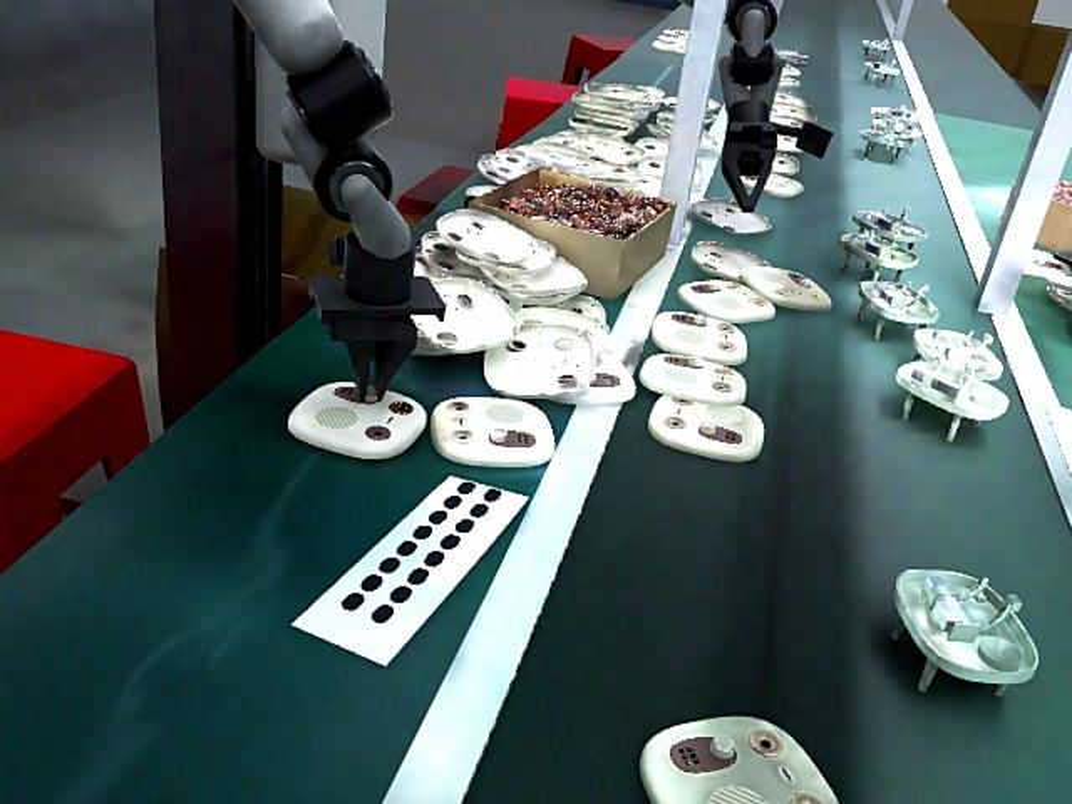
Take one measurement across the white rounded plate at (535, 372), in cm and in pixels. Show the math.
True span ~ 10.7 cm
Edges: (484, 360), (595, 360)
Apparent span = 595 - 484 = 111 px
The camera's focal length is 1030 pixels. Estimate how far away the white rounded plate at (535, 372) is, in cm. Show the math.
Distance from the camera = focal length * true span / apparent span = 1030 * 10.7 / 111 = 99.3 cm
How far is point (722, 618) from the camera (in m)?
0.725
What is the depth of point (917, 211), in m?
1.710
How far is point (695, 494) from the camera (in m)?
0.862
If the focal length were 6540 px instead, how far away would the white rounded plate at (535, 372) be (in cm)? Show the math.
Distance from the camera = focal length * true span / apparent span = 6540 * 10.7 / 111 = 630.4 cm
